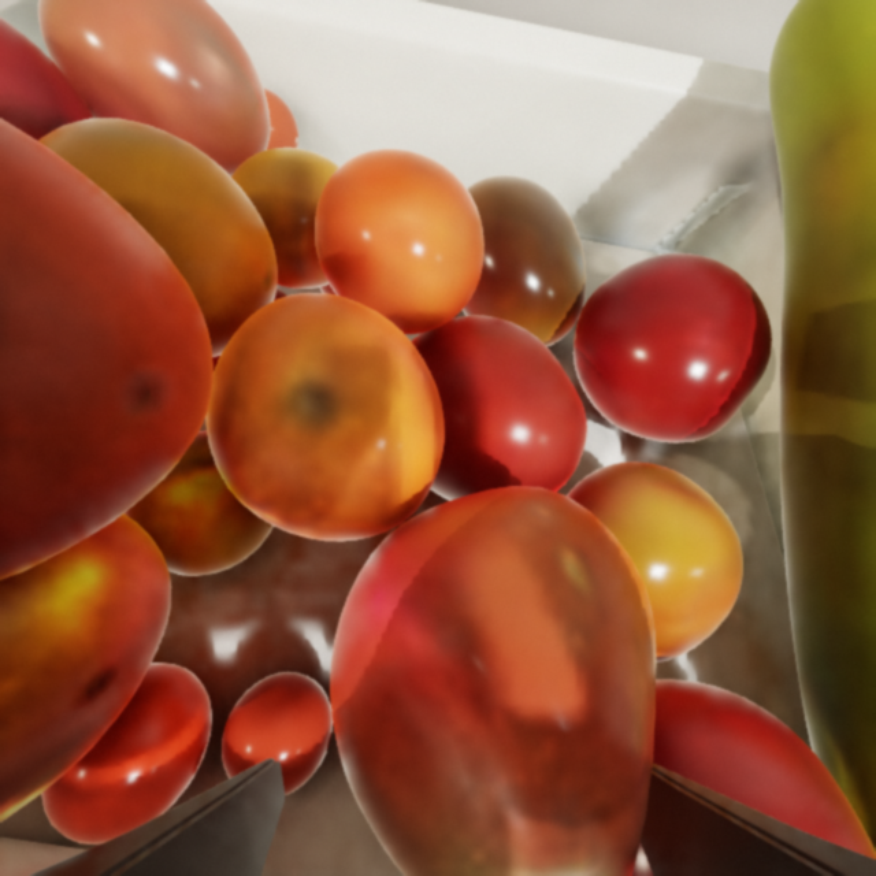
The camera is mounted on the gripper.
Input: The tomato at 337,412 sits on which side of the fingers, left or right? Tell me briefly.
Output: I'd say left.
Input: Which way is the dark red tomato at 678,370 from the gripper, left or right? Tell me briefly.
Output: right
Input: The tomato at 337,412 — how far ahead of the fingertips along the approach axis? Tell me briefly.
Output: Around 0.7 in to go.
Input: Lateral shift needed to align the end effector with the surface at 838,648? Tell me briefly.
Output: Estimate: 4.4 in to the right.
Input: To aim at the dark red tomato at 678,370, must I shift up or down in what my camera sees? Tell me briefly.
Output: Nudge it up.
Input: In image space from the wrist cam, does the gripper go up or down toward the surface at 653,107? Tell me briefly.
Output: Go up.
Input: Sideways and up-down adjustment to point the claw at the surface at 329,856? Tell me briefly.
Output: Needs 1.4 in to the left and 2.3 in down to point at the surface at 329,856.
